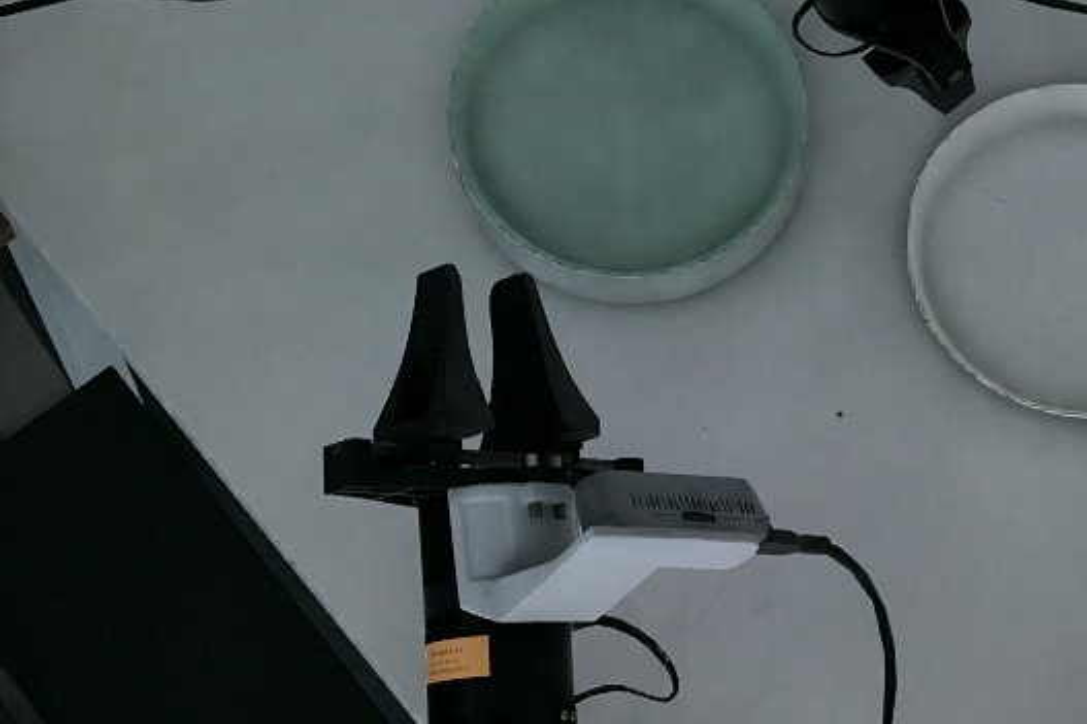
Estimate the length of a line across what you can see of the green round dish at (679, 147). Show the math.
True size ≈ 18.4 cm
Edge pixels: (454, 70), (800, 156)
Size in pixels = √((800 − 454)² + (156 − 70)²) = 357 px
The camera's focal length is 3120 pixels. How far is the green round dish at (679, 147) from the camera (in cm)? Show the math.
Depth = focal length × true size ÷ size in pixels = 3120 × 18.4 ÷ 357 = 160.8 cm
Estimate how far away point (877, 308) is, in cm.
160.6
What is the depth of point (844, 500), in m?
1.567
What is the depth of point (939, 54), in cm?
149.5
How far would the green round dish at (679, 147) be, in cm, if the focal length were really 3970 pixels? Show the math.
Depth = focal length × true size ÷ size in pixels = 3970 × 18.4 ÷ 357 = 204.6 cm
